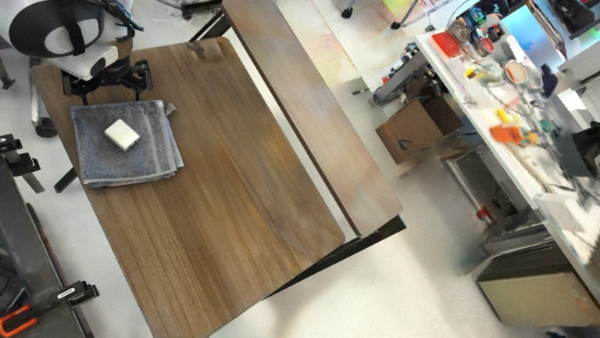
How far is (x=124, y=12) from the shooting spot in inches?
16.89

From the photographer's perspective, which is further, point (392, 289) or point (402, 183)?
point (402, 183)

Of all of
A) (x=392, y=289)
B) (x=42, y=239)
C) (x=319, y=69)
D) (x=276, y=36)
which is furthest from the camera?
(x=319, y=69)

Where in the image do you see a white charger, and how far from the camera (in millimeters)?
(123, 134), 625 millimeters

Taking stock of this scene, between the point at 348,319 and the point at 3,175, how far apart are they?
52.69 inches

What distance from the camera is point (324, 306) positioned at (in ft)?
4.754

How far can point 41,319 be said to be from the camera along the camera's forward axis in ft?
1.597

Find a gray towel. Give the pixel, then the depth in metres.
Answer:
(103, 161), 0.624 metres

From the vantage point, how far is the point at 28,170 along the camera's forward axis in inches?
23.74

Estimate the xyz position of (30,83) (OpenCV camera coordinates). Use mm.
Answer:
(-962, -306, 1178)

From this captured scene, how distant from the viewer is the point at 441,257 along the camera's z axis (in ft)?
6.001

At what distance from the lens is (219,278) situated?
647 millimetres

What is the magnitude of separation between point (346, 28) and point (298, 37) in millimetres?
428

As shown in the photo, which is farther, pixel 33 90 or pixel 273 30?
pixel 33 90

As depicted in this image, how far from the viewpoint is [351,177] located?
0.716 meters

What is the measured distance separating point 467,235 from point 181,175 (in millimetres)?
1836

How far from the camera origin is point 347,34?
2259 mm

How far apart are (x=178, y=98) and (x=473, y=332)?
1.833 m

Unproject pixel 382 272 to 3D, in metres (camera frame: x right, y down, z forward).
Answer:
(0.409, 0.514, 1.636)
